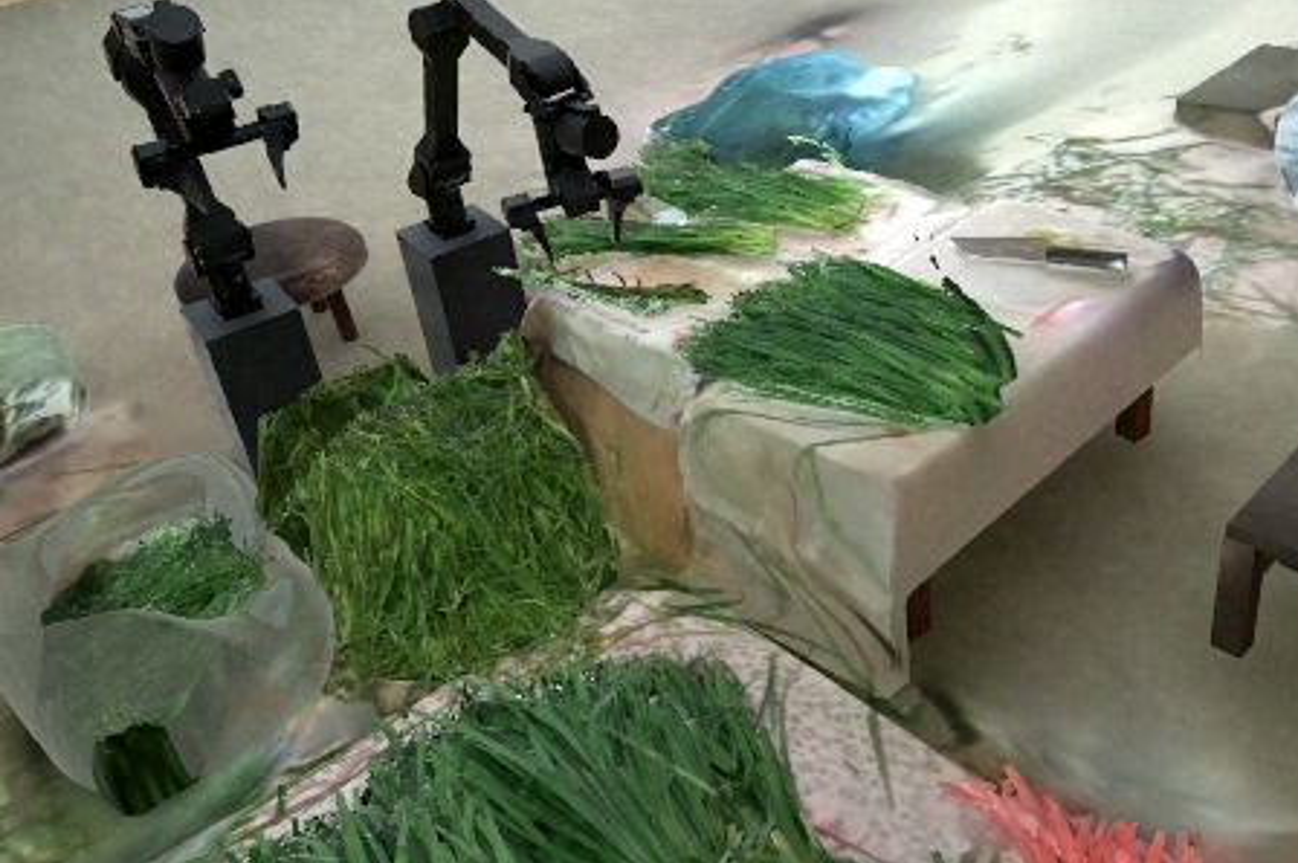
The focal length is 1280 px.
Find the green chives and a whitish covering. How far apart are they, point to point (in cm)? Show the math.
Green chives: at (155, 638), depth ~ 139.5 cm
Whitish covering: at (824, 493), depth ~ 145.9 cm
Offset in the image plane ~ 74.7 cm
Depth offset = 145.9 - 139.5 = 6.4 cm
Total distance = sqrt(offset in the image plane**2 + depth offset**2) = sqrt(74.7**2 + 6.4**2) = 75.0 cm
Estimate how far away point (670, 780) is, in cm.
123.6
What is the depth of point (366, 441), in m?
1.750
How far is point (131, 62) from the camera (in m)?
1.745
